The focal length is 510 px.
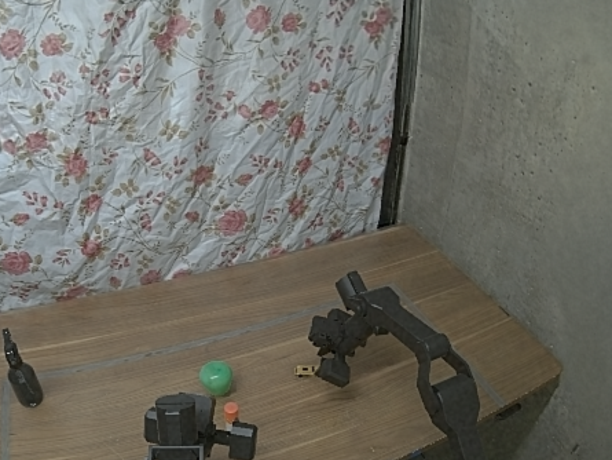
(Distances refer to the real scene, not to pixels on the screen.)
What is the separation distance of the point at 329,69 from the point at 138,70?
0.51 metres

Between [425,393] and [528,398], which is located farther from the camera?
[528,398]

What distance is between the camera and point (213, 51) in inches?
44.55

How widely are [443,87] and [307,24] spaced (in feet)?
1.45

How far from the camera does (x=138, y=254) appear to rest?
130.2cm

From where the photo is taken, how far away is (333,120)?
1.40m

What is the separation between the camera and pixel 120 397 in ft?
3.43

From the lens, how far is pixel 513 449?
1371mm

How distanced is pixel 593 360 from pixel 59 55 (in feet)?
4.54

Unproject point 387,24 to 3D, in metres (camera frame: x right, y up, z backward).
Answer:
(0.235, 0.554, -1.318)

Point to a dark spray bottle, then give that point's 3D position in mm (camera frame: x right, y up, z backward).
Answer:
(22, 373), at (-577, -319, -931)

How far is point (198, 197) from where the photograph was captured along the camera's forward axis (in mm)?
1317

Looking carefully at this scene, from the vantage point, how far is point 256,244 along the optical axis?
4.883 feet

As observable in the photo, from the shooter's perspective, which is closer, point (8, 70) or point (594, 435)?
point (8, 70)

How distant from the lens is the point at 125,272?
132.0 cm

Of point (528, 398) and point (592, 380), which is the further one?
point (528, 398)

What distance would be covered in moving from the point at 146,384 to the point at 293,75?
0.83 metres

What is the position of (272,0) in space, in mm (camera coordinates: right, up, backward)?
(-69, 543, -1134)
